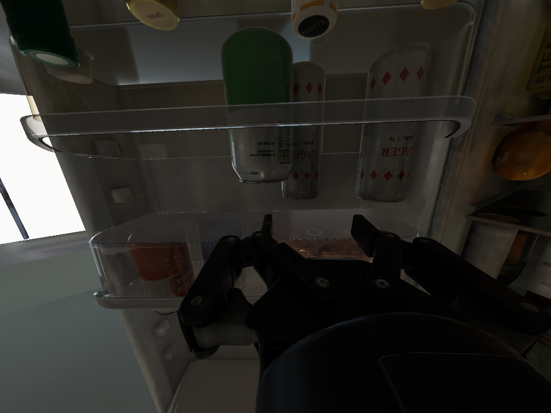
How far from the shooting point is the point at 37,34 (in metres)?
0.105

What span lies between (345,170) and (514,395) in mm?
267

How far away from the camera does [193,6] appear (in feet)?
0.701

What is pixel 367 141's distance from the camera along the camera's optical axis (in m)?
0.196

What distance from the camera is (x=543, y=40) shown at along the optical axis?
0.274 m

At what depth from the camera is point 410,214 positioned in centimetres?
20.4

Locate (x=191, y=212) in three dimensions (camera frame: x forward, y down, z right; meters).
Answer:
(0.291, 0.010, -0.145)

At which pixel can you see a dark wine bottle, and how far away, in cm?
[51, 28], 10.8 cm

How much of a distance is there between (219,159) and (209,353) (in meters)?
0.244

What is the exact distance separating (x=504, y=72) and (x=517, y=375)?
48.7cm

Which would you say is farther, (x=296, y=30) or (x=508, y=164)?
(x=508, y=164)

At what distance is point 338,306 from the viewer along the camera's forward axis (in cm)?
6.9

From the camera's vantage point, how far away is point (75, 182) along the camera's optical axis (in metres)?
0.191

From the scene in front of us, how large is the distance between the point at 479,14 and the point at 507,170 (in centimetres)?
29.4

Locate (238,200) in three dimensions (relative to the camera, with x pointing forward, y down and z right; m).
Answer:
(0.284, -0.009, -0.062)

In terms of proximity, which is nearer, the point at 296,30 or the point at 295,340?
the point at 295,340

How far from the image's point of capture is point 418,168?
19.0cm

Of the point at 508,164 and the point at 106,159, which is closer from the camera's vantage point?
the point at 106,159
